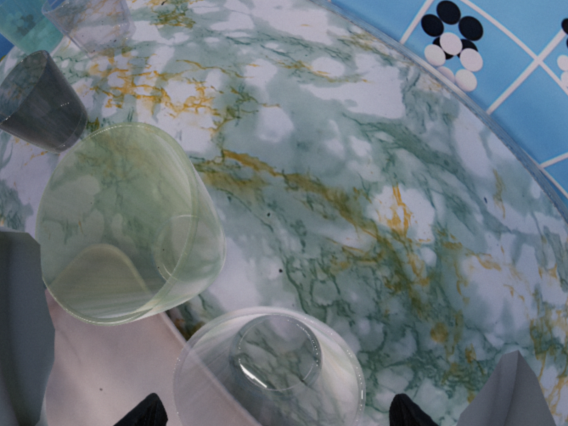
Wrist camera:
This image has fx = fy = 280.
the pale green glass @ (105, 232) sideways correction - 94 mm left
Image-frame vertical shift to point the jaws at the pale green glass @ (105, 232) - up
range to the clear glass @ (308, 383) from gripper tips - 67 mm
offset from gripper axis to the dark grey glass @ (42, 98) - 177 mm left; 139 mm up
lateral and vertical gripper move to the point at (165, 67) - 106 mm left; 162 mm up
